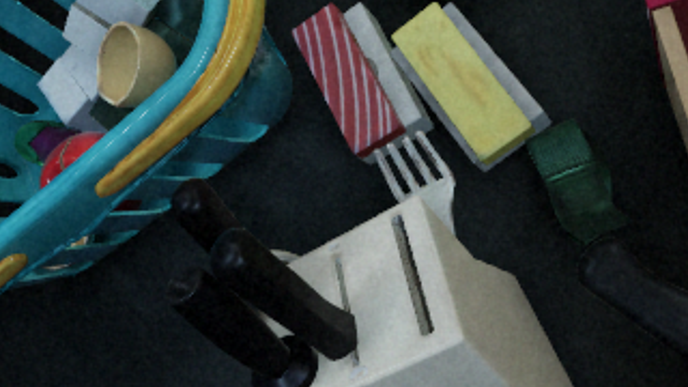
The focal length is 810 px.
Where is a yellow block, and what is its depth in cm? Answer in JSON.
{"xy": [484, 132], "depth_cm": 34.6}
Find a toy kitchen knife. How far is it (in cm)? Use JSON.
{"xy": [259, 269], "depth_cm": 23.1}
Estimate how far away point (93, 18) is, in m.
0.435
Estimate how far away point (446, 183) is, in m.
0.309
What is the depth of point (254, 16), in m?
0.304
